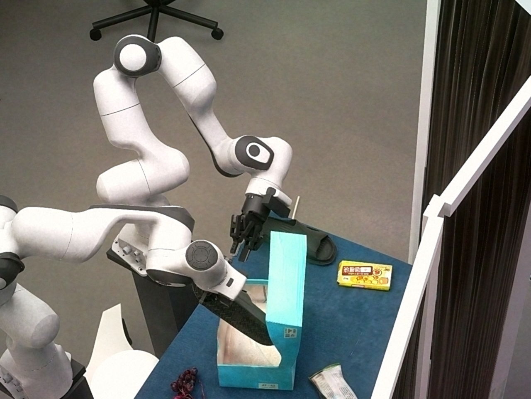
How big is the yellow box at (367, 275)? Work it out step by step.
True size: about 15.2 cm
Edges: (338, 272), (391, 278)
Apparent size = sqrt((391 - 338)^2 + (278 - 272)^2) = 53 px
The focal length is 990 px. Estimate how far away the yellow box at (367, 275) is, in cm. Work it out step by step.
Depth = focal length * true size / apparent size = 990 * 15.2 / 53 = 283.9 cm
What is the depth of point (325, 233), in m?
2.92
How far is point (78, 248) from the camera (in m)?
2.11
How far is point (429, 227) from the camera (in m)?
1.59
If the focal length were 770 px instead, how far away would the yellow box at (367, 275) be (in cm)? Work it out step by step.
Depth = focal length * true size / apparent size = 770 * 15.2 / 53 = 220.8 cm
